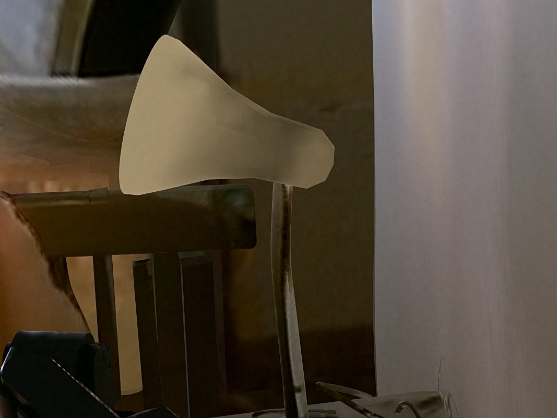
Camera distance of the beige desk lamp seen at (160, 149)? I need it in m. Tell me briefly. Roughly 2.09m from the viewpoint.
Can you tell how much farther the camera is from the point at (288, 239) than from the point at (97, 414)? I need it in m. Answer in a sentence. My estimate is 0.45m.
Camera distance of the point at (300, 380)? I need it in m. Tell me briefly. Maybe 2.31m.
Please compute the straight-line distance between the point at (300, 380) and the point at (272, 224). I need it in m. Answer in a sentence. They're about 0.18m apart.
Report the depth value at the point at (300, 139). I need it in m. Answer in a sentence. The point at (300, 139) sits about 2.11m away.
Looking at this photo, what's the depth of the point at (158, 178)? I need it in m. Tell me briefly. About 2.11m.
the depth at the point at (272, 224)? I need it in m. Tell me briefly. Roughly 2.23m from the viewpoint.
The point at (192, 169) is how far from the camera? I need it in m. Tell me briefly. 2.11m.
